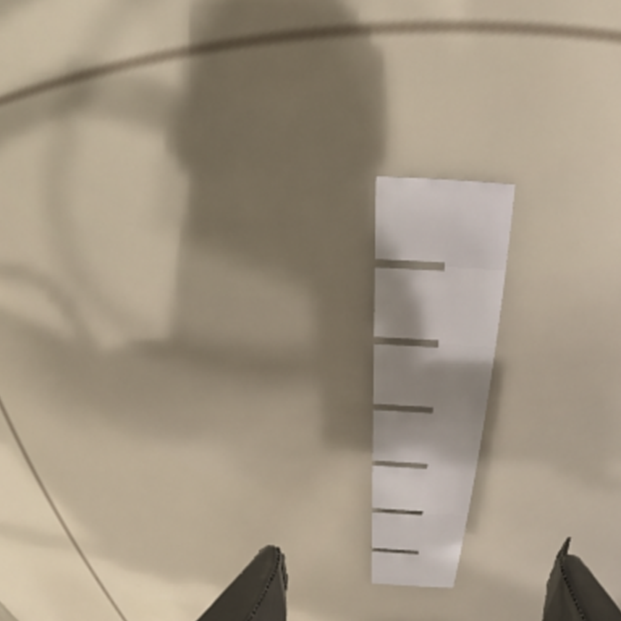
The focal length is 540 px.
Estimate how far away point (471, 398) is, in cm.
13.6
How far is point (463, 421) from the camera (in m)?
0.140
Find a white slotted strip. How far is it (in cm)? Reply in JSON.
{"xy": [408, 209], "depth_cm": 11.2}
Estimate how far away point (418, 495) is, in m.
0.155
